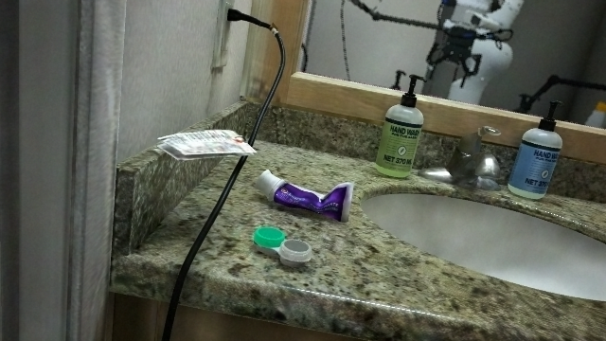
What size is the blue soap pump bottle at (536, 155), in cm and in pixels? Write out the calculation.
True size ≈ 12.8 cm
Opposite edges: (523, 197), (545, 130)
Size in pixels = √((545 − 523)² + (197 − 130)²) = 71 px
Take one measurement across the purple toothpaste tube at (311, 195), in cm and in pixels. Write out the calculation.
True size ≈ 10.2 cm
Opposite edges: (271, 189), (351, 202)
Size in pixels = √((351 − 271)² + (202 − 189)²) = 81 px
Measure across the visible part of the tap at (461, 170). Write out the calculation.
True size ≈ 6.2 cm
Opposite edges: (458, 185), (465, 153)
Size in pixels = √((465 − 458)² + (185 − 153)²) = 33 px
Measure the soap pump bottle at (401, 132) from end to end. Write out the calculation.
True size ≈ 12.6 cm
Opposite edges: (391, 175), (407, 107)
Size in pixels = √((407 − 391)² + (175 − 107)²) = 70 px
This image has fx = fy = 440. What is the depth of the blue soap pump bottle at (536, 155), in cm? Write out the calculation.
Distance from the camera = focal length × true size ÷ size in pixels = 440 × 12.8 ÷ 71 = 79.3 cm
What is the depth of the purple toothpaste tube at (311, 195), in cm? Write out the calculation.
Distance from the camera = focal length × true size ÷ size in pixels = 440 × 10.2 ÷ 81 = 55.4 cm
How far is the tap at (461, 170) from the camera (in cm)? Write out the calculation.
Distance from the camera = focal length × true size ÷ size in pixels = 440 × 6.2 ÷ 33 = 82.7 cm
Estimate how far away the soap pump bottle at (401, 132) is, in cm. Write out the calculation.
Distance from the camera = focal length × true size ÷ size in pixels = 440 × 12.6 ÷ 70 = 79.2 cm
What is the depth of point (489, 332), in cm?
38.2
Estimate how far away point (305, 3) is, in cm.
83.9
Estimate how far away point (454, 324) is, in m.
0.383
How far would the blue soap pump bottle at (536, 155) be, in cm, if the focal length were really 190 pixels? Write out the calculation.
Distance from the camera = focal length × true size ÷ size in pixels = 190 × 12.8 ÷ 71 = 34.3 cm
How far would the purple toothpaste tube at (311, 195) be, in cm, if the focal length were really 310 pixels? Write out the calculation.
Distance from the camera = focal length × true size ÷ size in pixels = 310 × 10.2 ÷ 81 = 39.0 cm
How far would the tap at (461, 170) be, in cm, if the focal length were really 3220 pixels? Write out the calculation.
Distance from the camera = focal length × true size ÷ size in pixels = 3220 × 6.2 ÷ 33 = 605.0 cm
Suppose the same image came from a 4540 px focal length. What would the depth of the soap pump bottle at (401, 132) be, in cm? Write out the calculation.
Distance from the camera = focal length × true size ÷ size in pixels = 4540 × 12.6 ÷ 70 = 817.2 cm
